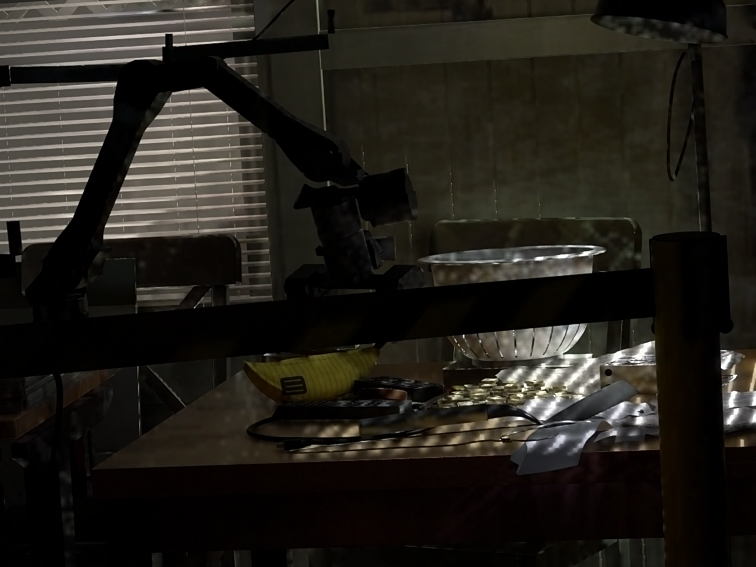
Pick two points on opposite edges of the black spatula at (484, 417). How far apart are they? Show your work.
True size ~ 33.6 cm
Endpoints: (361, 436), (634, 395)
Size in the image = sqrt((634 - 361)**2 + (436 - 395)**2) = 276 px
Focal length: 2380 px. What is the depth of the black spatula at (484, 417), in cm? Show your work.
Distance from the camera = focal length * true size / size in the image = 2380 * 33.6 / 276 = 289.7 cm
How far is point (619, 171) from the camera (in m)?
4.277
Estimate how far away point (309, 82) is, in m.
4.307
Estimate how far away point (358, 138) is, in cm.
432.7
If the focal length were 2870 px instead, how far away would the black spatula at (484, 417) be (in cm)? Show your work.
Distance from the camera = focal length * true size / size in the image = 2870 * 33.6 / 276 = 349.4 cm
